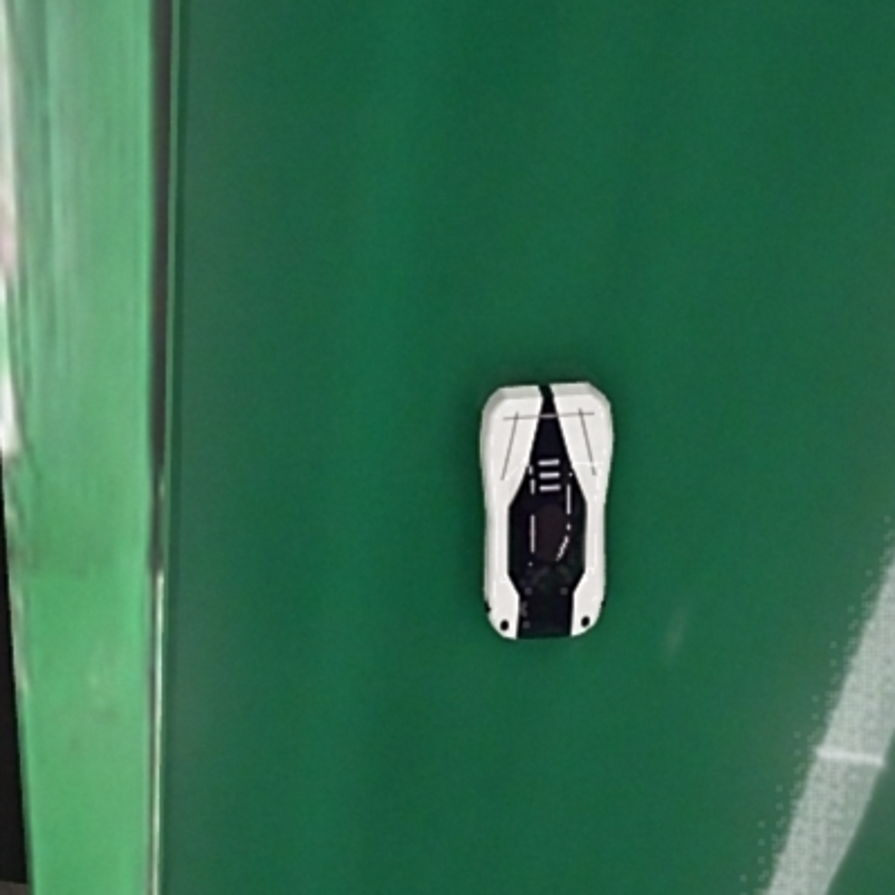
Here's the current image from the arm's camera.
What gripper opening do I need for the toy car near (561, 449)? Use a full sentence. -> The real-world width of the toy car near (561, 449) is close to 1.2 in.
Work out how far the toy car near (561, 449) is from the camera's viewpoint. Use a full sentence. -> The camera is separated from the toy car near (561, 449) by 10.4 in.
